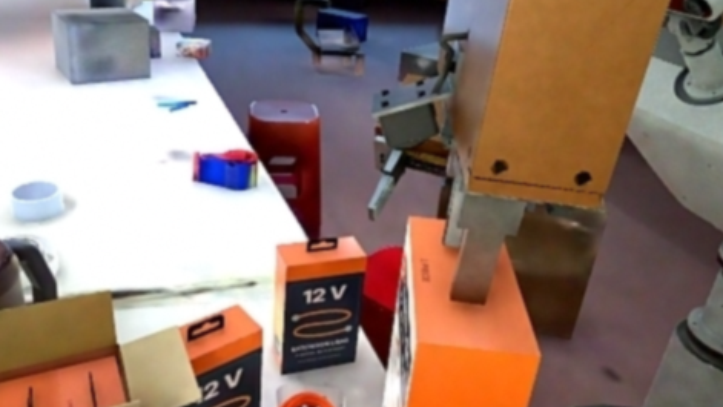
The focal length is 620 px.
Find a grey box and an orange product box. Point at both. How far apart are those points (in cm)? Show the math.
Grey box: pixel (122, 31), depth ~ 192.7 cm
Orange product box: pixel (330, 291), depth ~ 81.7 cm
Difference across the image ~ 88.1 cm
Depth difference = 192.7 - 81.7 = 111.0 cm
Straight-line distance = sqrt(difference across the image**2 + depth difference**2) = sqrt(88.1**2 + 111.0**2) = 141.7 cm
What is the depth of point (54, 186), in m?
1.225
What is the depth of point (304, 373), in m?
0.860
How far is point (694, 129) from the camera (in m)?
0.766
